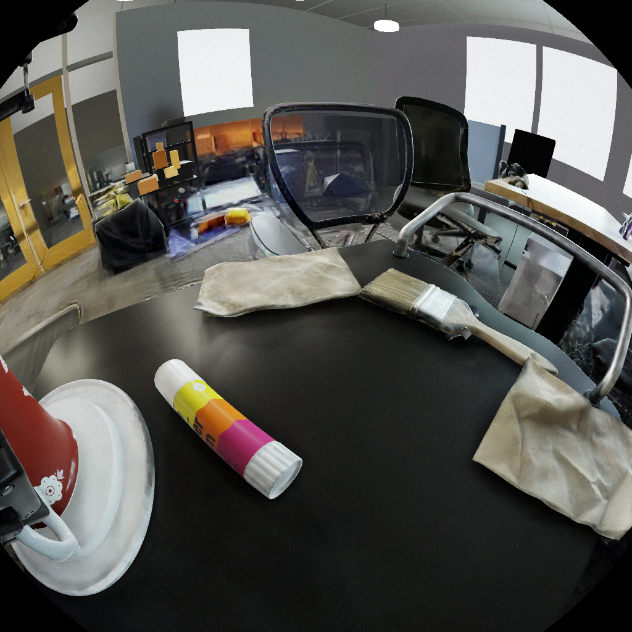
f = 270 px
[request] Is the office chair seen at (343, 141) in front of the glue stick seen at (195, 405), as seen from the camera?
[reply] Nope
[request] Does the surface at (121, 347) appear closer to the camera than the surface at (403, 198) in this picture?
[reply] Yep
[request] How much more distant from the viewpoint is the surface at (141, 444) than the surface at (345, 592)?
[reply] 6.0cm
[request] what is distance of the paint brush seen at (387, 294) to the camera
[reply] 24.8cm
[request] The surface at (166, 298) — depth?
[reply] 28.0cm
[request] What's the distance from my viewpoint to the surface at (260, 494)?
[reply] 13.2cm
[request] Range to the surface at (221, 295)?
[reply] 26.8cm
